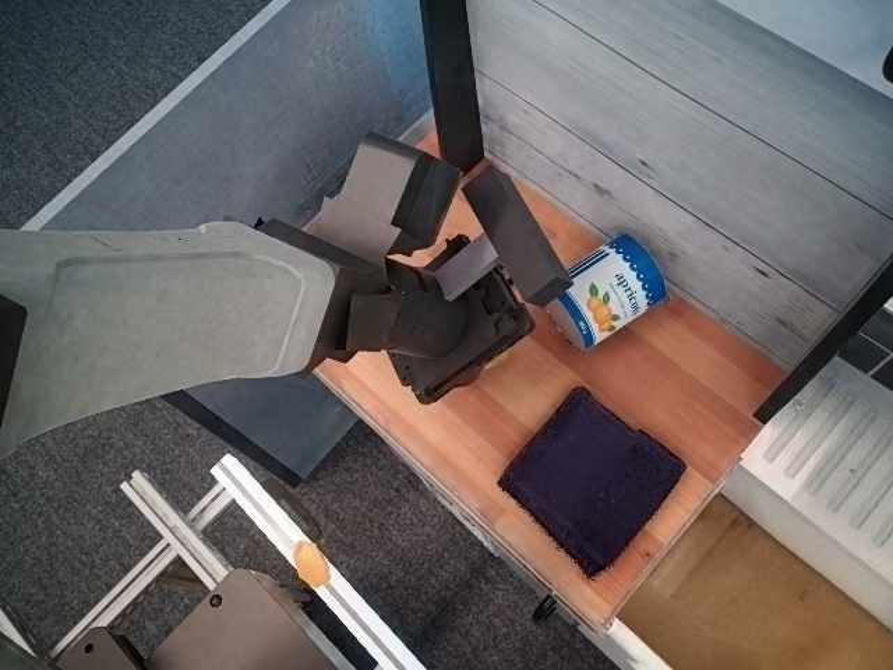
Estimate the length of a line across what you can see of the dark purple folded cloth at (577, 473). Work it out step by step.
True size ≈ 10.3 cm
Edges: (533, 437), (643, 527)
Apparent size = √((643 - 533)² + (527 - 437)²) = 142 px
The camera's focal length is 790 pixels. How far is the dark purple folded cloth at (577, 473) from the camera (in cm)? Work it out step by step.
Depth = focal length · true size / apparent size = 790 · 10.3 / 142 = 57.3 cm
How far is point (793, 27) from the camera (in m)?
0.319
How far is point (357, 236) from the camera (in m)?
0.431
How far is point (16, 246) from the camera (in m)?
0.232
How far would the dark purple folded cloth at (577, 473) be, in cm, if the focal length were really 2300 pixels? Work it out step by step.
Depth = focal length · true size / apparent size = 2300 · 10.3 / 142 = 166.8 cm
